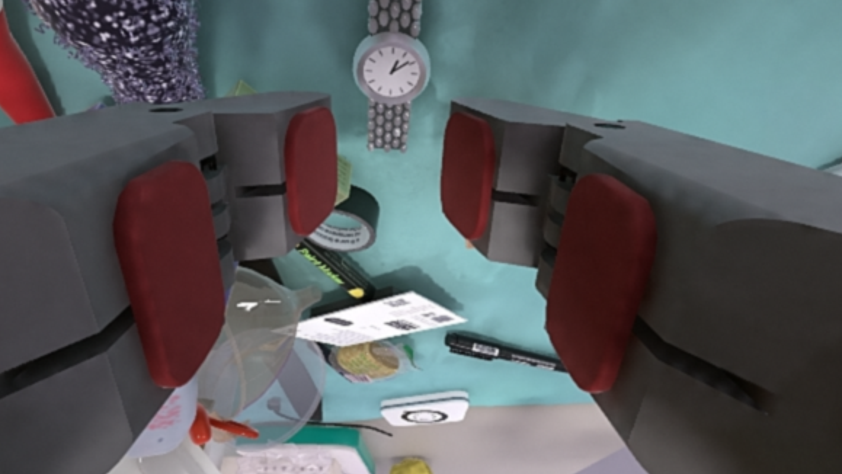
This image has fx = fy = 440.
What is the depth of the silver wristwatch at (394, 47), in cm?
14.7
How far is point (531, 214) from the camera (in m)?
0.10
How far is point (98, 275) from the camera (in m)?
0.05
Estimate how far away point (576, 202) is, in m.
0.07
